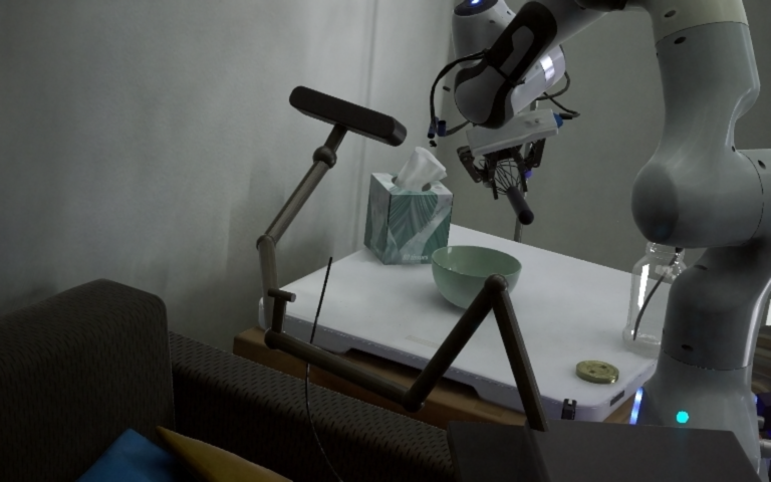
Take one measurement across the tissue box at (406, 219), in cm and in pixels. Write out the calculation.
Actual size ≈ 15.4 cm
Edges: (366, 216), (449, 224)
Size in the image = sqrt((449 - 366)^2 + (224 - 216)^2) = 83 px
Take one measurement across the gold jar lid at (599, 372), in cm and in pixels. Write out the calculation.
Actual size ≈ 6.4 cm
Edges: (576, 368), (618, 376)
Size in the image = sqrt((618 - 576)^2 + (376 - 368)^2) = 43 px
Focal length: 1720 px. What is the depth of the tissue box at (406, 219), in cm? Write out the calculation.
Distance = focal length * actual size / size in the image = 1720 * 15.4 / 83 = 319.1 cm
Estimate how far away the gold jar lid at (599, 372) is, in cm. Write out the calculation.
Distance = focal length * actual size / size in the image = 1720 * 6.4 / 43 = 256.0 cm
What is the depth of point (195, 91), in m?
2.829
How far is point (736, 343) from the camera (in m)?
1.988
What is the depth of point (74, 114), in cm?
257.0
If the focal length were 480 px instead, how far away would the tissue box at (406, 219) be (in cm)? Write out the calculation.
Distance = focal length * actual size / size in the image = 480 * 15.4 / 83 = 89.1 cm
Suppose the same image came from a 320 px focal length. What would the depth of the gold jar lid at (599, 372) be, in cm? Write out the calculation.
Distance = focal length * actual size / size in the image = 320 * 6.4 / 43 = 47.6 cm
